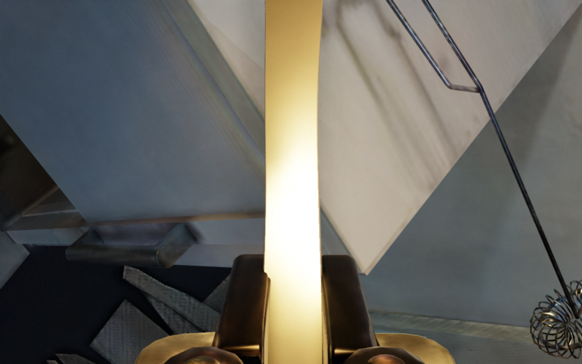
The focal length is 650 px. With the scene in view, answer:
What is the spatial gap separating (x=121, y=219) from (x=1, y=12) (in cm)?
18.0

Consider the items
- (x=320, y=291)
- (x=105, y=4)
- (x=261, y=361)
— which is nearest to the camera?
(x=261, y=361)

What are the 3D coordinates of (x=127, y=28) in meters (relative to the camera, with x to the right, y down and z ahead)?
(-0.085, -0.079, 0.339)

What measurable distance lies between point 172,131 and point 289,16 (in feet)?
0.756

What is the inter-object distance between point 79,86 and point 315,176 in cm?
32.4

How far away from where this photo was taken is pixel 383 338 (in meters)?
0.102

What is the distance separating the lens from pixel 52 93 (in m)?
0.448

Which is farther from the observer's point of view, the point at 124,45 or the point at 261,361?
the point at 124,45

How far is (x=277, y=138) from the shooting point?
0.136 meters

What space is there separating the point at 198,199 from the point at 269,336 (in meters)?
0.308

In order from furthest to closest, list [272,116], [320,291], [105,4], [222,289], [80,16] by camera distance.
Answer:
[222,289]
[80,16]
[105,4]
[272,116]
[320,291]

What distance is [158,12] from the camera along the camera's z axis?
1.026ft

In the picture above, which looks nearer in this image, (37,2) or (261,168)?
(261,168)

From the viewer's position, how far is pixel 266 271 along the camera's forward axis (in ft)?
0.384

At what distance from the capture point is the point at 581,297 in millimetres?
333

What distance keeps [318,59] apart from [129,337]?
821 millimetres

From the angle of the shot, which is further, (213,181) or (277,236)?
(213,181)

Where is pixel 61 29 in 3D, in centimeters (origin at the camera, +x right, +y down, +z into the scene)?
(-13.5, -9.0, 38.3)

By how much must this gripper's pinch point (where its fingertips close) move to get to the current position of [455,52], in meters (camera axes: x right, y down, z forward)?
(0.068, -0.078, 0.141)

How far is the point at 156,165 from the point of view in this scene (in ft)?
1.375

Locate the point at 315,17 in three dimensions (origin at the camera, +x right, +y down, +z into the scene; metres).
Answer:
(0.006, -0.040, 0.158)

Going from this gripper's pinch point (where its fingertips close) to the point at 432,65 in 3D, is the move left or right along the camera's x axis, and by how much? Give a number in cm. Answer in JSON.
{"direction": "right", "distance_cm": 5.6}

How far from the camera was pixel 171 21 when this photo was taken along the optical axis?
12.22 inches

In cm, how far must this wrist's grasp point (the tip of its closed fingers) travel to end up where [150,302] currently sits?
82.8

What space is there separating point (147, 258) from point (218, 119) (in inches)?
5.22

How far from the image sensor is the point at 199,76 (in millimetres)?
325

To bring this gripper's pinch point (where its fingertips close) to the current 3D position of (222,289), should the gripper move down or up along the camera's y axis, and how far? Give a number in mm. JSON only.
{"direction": "down", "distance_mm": 142}
